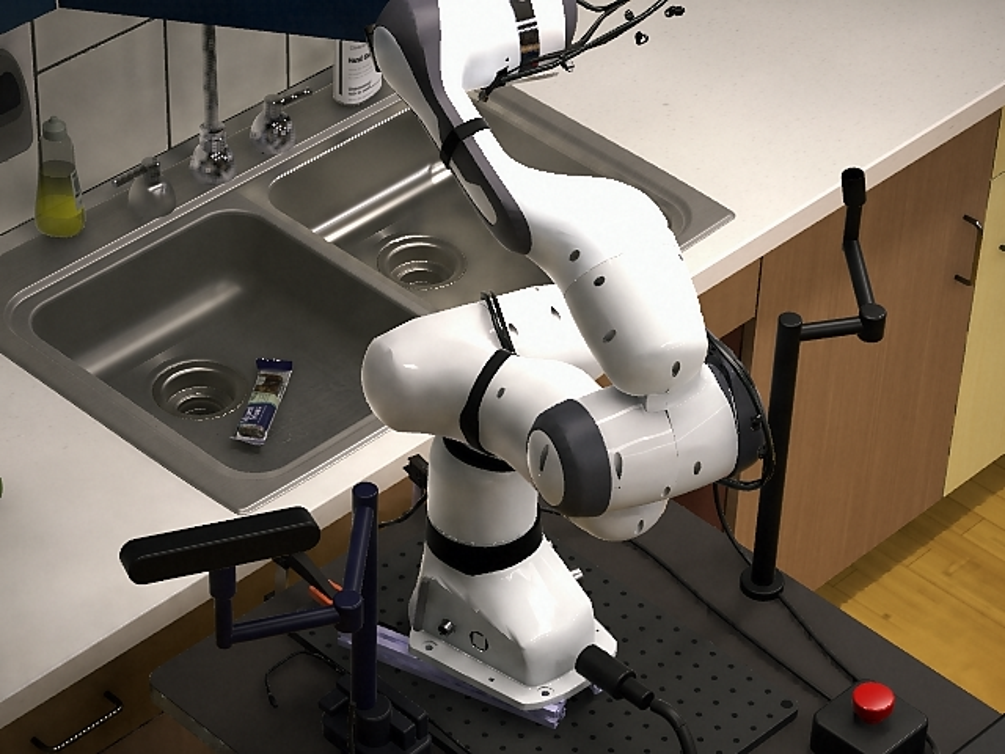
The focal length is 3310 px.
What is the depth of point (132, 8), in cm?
333.3
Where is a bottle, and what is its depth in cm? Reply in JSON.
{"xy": [58, 201], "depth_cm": 396.4}
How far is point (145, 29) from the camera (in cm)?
402.1
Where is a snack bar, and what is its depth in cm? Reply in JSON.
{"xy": [270, 387], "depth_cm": 397.0}
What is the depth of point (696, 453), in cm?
288.1
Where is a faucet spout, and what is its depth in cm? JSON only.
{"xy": [208, 82], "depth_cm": 402.6}
